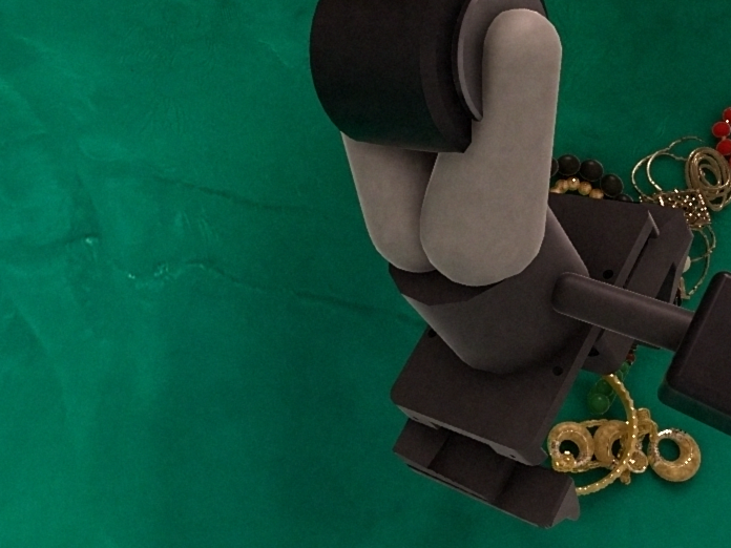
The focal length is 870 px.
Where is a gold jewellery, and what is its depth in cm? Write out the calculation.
Location: (600, 441)
Endpoints: (586, 420), (589, 467)
Span in the image = √((589 - 586)² + (467 - 420)²) = 47 px
Actual span ≈ 2.3 cm
Depth = focal length · actual span / span in the image = 870 · 2.3 / 47 = 42.6 cm
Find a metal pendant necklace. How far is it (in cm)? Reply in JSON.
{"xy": [703, 203], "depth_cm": 47.4}
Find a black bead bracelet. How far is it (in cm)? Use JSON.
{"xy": [606, 183], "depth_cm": 47.3}
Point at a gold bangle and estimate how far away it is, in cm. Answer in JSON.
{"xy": [626, 457], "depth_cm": 41.8}
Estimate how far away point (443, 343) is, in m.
0.33
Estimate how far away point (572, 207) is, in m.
0.33
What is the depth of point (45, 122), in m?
0.42
